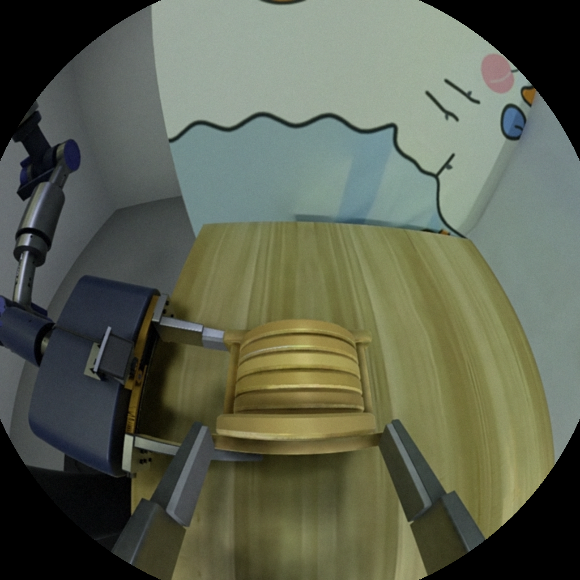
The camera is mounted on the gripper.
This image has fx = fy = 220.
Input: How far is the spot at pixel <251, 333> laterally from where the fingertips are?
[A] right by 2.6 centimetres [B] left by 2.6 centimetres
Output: [B]
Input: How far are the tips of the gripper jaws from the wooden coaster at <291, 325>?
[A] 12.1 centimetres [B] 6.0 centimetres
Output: [B]
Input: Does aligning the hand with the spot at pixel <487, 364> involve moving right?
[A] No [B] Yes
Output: [B]
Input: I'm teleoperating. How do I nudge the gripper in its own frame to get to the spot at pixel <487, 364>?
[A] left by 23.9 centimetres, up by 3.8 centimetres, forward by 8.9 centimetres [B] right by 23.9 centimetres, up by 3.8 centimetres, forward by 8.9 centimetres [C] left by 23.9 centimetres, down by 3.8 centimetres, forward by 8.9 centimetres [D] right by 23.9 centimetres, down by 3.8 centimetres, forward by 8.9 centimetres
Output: [D]
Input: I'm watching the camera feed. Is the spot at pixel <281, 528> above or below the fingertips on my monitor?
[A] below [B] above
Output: [A]
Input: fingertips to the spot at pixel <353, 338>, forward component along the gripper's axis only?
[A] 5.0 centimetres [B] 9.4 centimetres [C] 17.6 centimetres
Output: [A]
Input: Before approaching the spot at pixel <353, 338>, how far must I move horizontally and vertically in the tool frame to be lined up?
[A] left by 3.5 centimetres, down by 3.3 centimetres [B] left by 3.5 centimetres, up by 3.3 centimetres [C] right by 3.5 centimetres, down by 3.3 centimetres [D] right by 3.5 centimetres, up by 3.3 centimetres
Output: [D]
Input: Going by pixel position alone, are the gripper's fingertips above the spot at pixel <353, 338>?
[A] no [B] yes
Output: [A]
